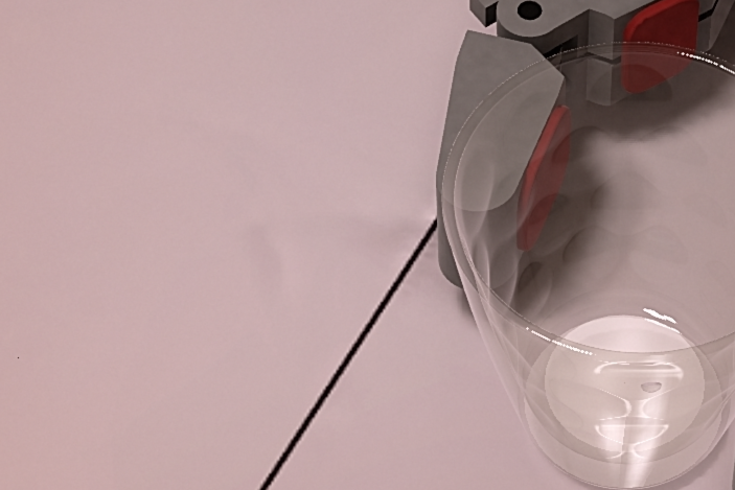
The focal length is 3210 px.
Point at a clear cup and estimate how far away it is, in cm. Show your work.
Position in the image: (659, 236)
Opposite edges: (515, 411), (725, 61)
Size in the image = sqrt((725 - 515)^2 + (411 - 61)^2) = 408 px
True size ≈ 9.1 cm
Distance from the camera = focal length * true size / size in the image = 3210 * 9.1 / 408 = 71.6 cm
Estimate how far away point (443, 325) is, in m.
0.785
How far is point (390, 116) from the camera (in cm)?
82.1
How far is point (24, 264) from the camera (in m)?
0.794
